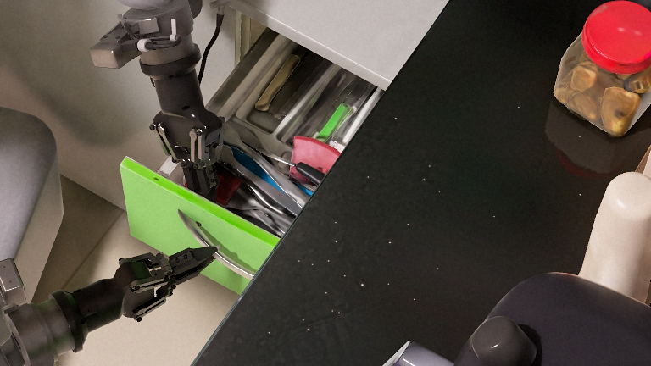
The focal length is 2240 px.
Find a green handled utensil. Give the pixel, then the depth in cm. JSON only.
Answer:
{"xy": [336, 123], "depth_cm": 272.6}

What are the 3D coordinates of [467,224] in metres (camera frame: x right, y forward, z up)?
(0.150, 2.357, -0.043)

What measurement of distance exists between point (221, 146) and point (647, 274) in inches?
22.34

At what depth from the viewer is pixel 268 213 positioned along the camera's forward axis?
2.626 m

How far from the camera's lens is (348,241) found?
233.9 centimetres

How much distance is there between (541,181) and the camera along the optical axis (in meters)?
2.388

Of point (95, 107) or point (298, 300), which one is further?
point (95, 107)

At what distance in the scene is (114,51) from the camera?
7.963 ft

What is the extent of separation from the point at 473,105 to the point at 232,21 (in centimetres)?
40.3

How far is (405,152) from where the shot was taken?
239.8 centimetres

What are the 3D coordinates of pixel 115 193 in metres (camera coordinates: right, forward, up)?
(-0.306, 3.261, -0.015)

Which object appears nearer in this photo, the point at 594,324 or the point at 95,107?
the point at 594,324

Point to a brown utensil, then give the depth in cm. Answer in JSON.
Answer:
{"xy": [295, 58], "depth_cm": 277.1}

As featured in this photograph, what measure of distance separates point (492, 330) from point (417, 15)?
74.4 cm

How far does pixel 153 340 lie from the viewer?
126.31 inches

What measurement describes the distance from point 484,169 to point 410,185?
0.271 ft

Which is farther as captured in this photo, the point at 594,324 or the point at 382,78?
the point at 382,78

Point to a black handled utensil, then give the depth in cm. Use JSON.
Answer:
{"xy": [312, 176], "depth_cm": 263.8}

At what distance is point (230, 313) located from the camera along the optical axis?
7.506 ft

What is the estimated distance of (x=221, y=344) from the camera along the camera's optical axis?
7.446ft
